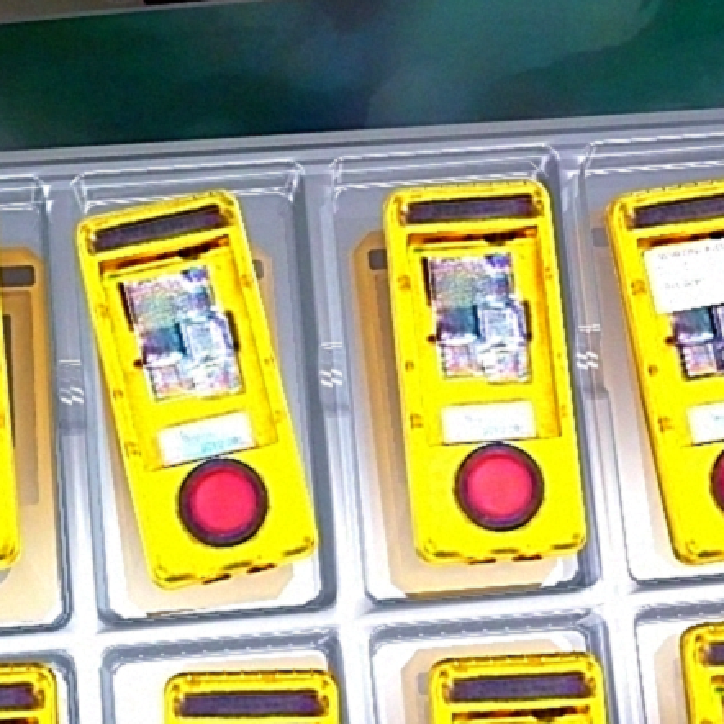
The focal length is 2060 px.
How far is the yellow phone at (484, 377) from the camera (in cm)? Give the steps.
Real size ≈ 14.0 cm
Opposite edges: (466, 183), (502, 561)
Size in the image = √((502 − 466)² + (561 − 183)²) = 380 px
Depth = focal length × real size ÷ size in the image = 2060 × 14.0 ÷ 380 = 75.9 cm
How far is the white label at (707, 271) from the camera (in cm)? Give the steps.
Real size ≈ 2.4 cm
Opposite edges: (703, 242), (713, 304)
Size in the image = √((713 − 703)² + (304 − 242)²) = 63 px
Depth = focal length × real size ÷ size in the image = 2060 × 2.4 ÷ 63 = 78.5 cm
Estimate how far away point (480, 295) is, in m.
0.762
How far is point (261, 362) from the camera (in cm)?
74.6
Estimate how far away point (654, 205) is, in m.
0.765
